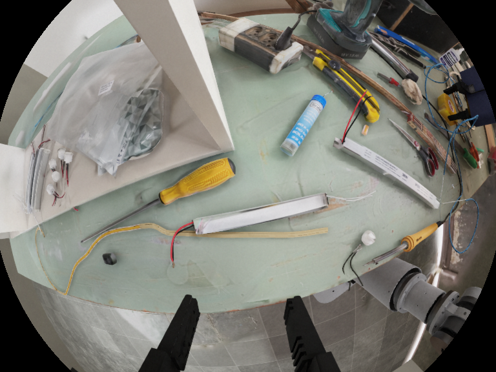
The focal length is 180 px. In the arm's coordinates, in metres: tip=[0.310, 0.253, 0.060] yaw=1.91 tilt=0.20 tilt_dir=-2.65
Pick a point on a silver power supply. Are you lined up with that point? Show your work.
Silver power supply: pixel (281, 211)
Where the gripper would land: (249, 237)
Gap right in the picture ≈ 0.041 m
Gap up in the picture ≈ 0.038 m
Picture right, in the arm's axes = (cos(yaw), sin(yaw)) = (cos(1.91), sin(1.91)) = (-0.333, 0.943)
Picture up, in the arm's axes = (-sin(yaw), cos(yaw)) = (-0.943, -0.333)
Move = gap right × picture right + gap up × picture up = 0.041 × (-0.333, 0.943) + 0.038 × (-0.943, -0.333) = (-0.049, 0.026) m
New position = tip + move = (0.310, 0.253) + (-0.049, 0.026) = (0.261, 0.279) m
Distance to move = √((-0.049)² + 0.026²) = 0.055 m
Lined up (within 0.02 m)? 0.055 ≥ 0.02, so no
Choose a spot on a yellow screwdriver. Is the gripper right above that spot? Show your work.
Yellow screwdriver: pixel (190, 186)
Where the gripper would land: (249, 237)
Gap right in the picture ≈ -0.072 m
Gap up in the picture ≈ 0.069 m
Picture right, in the arm's axes = (cos(yaw), sin(yaw)) = (cos(1.91), sin(1.91)) = (-0.333, 0.943)
Picture up, in the arm's axes = (-sin(yaw), cos(yaw)) = (-0.943, -0.333)
Move = gap right × picture right + gap up × picture up = -0.072 × (-0.333, 0.943) + 0.069 × (-0.943, -0.333) = (-0.041, -0.091) m
New position = tip + move = (0.310, 0.253) + (-0.041, -0.091) = (0.269, 0.162) m
Distance to move = √((-0.041)² + (-0.091)²) = 0.100 m
Lined up (within 0.02 m)? 0.100 ≥ 0.02, so no
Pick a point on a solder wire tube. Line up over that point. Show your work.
Solder wire tube: pixel (298, 136)
Where the gripper would land: (249, 237)
Gap right in the picture ≈ 0.064 m
Gap up in the picture ≈ 0.133 m
Picture right, in the arm's axes = (cos(yaw), sin(yaw)) = (cos(1.91), sin(1.91)) = (-0.333, 0.943)
Picture up, in the arm's axes = (-sin(yaw), cos(yaw)) = (-0.943, -0.333)
Move = gap right × picture right + gap up × picture up = 0.064 × (-0.333, 0.943) + 0.133 × (-0.943, -0.333) = (-0.147, 0.016) m
New position = tip + move = (0.310, 0.253) + (-0.147, 0.016) = (0.163, 0.269) m
Distance to move = √((-0.147)² + 0.016²) = 0.148 m
Lined up to begin with (within 0.02 m)? 0.148 ≥ 0.02, so no
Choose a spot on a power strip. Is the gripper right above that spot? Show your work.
Power strip: pixel (237, 38)
Where the gripper would land: (249, 237)
Gap right in the picture ≈ -0.016 m
Gap up in the picture ≈ 0.297 m
Picture right, in the arm's axes = (cos(yaw), sin(yaw)) = (cos(1.91), sin(1.91)) = (-0.333, 0.943)
Picture up, in the arm's axes = (-sin(yaw), cos(yaw)) = (-0.943, -0.333)
Move = gap right × picture right + gap up × picture up = -0.016 × (-0.333, 0.943) + 0.297 × (-0.943, -0.333) = (-0.275, -0.114) m
New position = tip + move = (0.310, 0.253) + (-0.275, -0.114) = (0.035, 0.139) m
Distance to move = √((-0.275)² + (-0.114)²) = 0.298 m
Lined up (within 0.02 m)? 0.298 ≥ 0.02, so no
